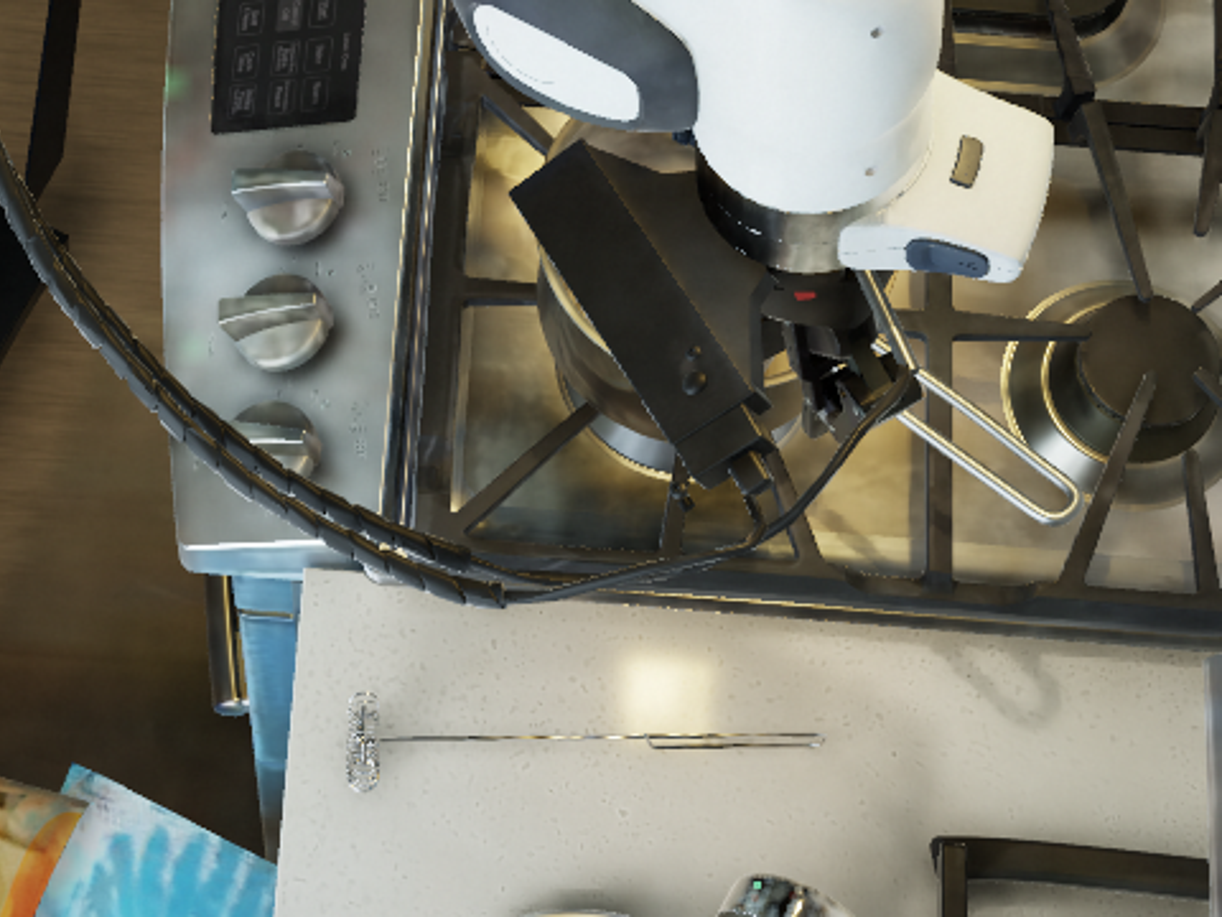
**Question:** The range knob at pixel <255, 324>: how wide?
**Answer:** ~0.05 metres

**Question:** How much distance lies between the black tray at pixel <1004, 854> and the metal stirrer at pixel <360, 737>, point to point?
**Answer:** ~0.31 metres

